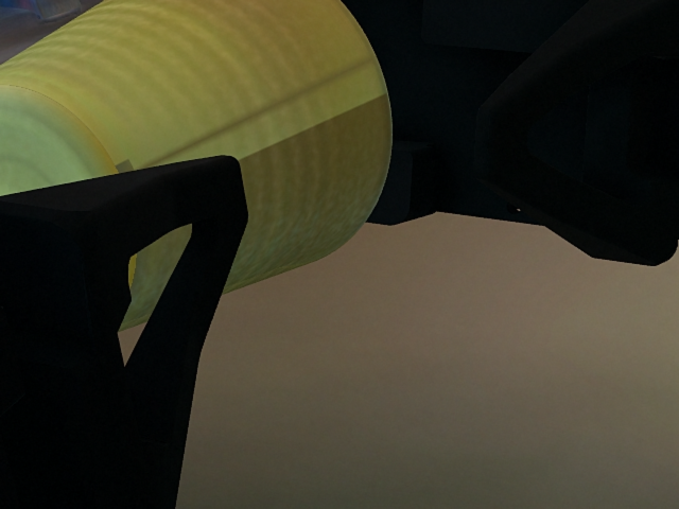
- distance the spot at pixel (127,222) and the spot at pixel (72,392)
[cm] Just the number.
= 3.0
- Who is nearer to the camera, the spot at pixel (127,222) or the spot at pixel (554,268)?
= spot at pixel (127,222)
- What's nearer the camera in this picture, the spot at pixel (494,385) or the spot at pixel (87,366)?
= spot at pixel (87,366)
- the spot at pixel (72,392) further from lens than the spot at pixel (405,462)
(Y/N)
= N
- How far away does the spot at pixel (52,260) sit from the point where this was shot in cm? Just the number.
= 27.7
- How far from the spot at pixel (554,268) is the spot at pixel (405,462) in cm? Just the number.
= 23.7
